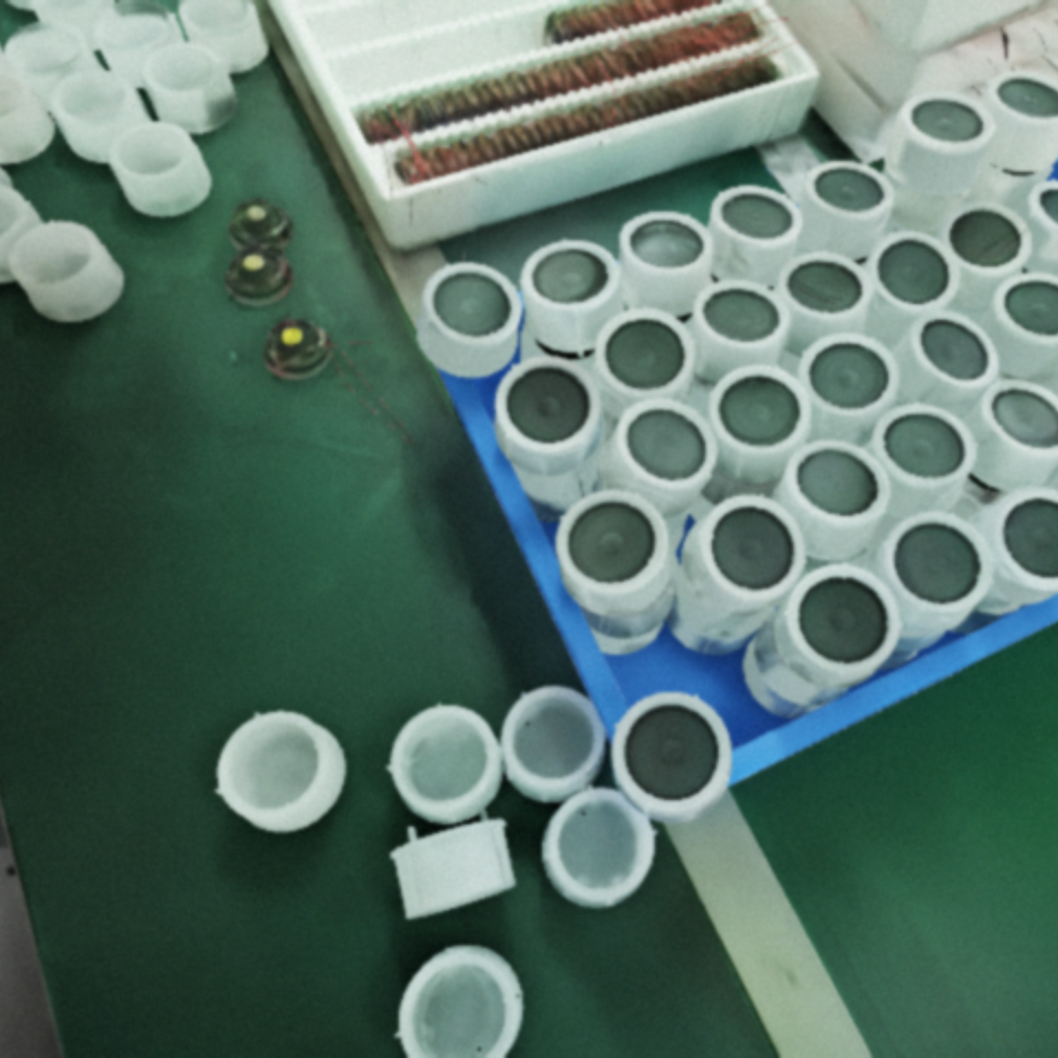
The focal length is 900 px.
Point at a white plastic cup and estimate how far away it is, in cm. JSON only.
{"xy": [470, 856], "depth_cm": 49.7}
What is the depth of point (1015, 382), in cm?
58.2
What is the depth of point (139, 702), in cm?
57.2
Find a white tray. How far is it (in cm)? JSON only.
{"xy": [499, 34], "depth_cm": 79.8}
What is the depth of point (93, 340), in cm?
67.5
